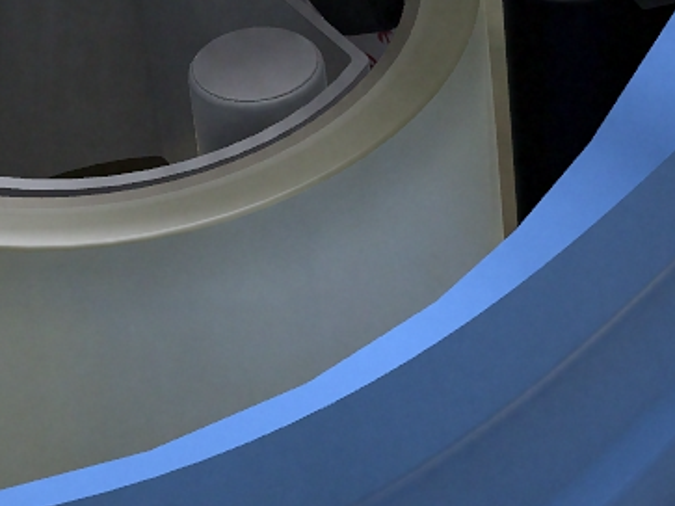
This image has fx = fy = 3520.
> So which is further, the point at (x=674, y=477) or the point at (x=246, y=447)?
The point at (x=674, y=477)
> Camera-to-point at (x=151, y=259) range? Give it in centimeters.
39.1 centimetres
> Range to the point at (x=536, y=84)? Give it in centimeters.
41.9 centimetres
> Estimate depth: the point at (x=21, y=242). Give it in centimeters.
39.1 centimetres
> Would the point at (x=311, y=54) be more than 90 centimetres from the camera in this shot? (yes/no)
No
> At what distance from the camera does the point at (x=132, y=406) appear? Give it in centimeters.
40.4 centimetres
